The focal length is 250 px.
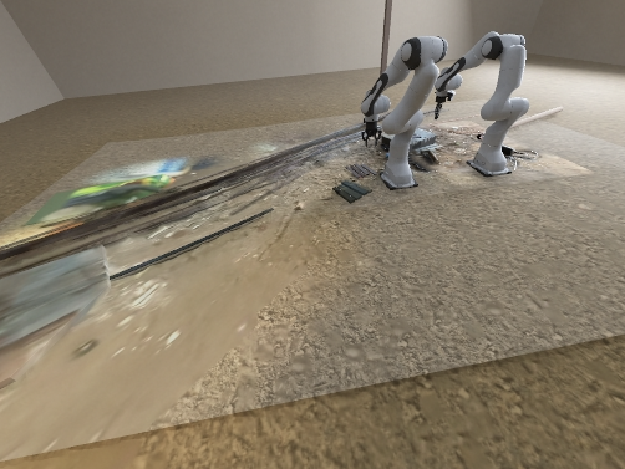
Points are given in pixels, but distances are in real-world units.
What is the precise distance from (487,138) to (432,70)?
666 millimetres

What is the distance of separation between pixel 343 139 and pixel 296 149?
1.431 ft

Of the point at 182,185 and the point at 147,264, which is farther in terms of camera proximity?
the point at 182,185

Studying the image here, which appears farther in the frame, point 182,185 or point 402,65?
point 182,185

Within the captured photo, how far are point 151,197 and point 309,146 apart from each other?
4.321 ft

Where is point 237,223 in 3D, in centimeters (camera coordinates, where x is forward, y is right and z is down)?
(146.7, -42.9, -6.7)

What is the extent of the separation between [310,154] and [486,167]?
1254 millimetres

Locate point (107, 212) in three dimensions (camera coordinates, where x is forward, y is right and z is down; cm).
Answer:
(175.8, -138.0, -15.5)

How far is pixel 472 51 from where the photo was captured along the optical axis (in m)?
1.45

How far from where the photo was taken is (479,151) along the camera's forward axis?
5.057 ft

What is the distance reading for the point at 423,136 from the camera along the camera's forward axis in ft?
6.69

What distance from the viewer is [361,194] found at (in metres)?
1.55

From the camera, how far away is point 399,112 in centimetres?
126.9

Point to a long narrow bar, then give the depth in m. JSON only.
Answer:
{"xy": [122, 214], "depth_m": 1.674}

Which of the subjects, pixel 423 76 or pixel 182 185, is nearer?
pixel 423 76

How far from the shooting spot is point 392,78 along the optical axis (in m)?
1.27

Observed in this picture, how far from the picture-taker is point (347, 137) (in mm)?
2366

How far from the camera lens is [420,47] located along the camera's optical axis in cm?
105.2
